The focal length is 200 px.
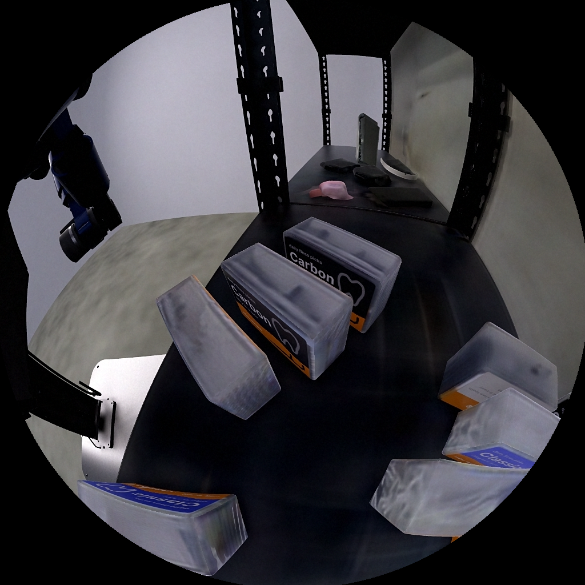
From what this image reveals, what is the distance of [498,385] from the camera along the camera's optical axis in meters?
0.062

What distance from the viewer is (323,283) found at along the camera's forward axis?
0.110 metres

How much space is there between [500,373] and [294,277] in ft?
0.428

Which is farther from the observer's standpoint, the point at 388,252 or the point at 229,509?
the point at 388,252

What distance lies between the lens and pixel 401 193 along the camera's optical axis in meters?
0.323

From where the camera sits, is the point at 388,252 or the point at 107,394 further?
the point at 107,394

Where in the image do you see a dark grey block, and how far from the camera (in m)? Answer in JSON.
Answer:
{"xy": [371, 131], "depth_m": 0.395}

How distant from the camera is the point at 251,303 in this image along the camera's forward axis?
126mm

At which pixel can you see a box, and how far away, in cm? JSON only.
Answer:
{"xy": [212, 366], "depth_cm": 8.3}

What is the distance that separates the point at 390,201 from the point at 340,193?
0.285 ft

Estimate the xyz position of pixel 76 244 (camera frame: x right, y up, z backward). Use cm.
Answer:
(-35.8, 7.9, -19.4)

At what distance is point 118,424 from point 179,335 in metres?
0.698

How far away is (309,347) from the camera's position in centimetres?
9.3

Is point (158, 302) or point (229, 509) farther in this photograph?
point (158, 302)

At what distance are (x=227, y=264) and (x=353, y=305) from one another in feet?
0.302

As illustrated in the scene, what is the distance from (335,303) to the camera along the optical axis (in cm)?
10.0

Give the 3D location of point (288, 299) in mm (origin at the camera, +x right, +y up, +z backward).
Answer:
(-2, -3, -105)

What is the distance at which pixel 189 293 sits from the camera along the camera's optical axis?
0.116 metres

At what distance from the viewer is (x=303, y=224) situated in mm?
159
